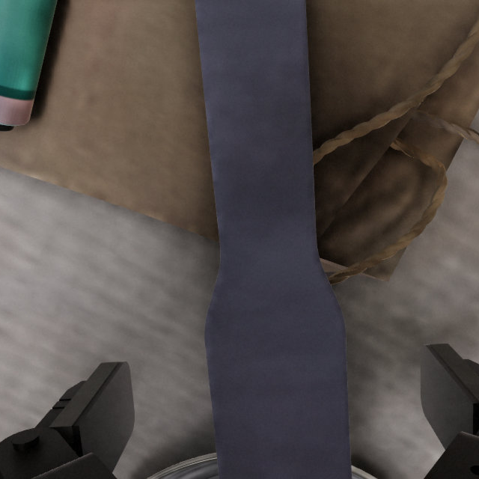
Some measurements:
### Are you pointing at the spot at pixel column 187, row 453 closely enough that the miss is under 0.034m? True or false?
False.

### Are you pointing at the spot at pixel column 37, row 387 closely enough that the miss is under 0.04m? True or false?
False.

### Forward gap along the gripper's pointing direction between gripper tips and the spot at pixel column 187, row 453? Use m. Just the number.
0.030

### how far till the fingertips are even with the spot at pixel column 37, row 387
Use m. Just the number.
0.023

